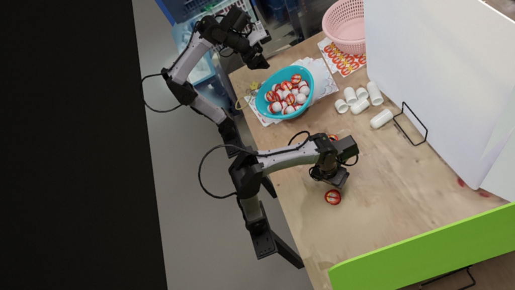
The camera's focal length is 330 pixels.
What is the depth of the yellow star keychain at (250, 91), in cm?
166.9
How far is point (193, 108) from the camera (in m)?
1.263
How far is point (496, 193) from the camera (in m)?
1.031
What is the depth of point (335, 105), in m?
1.368
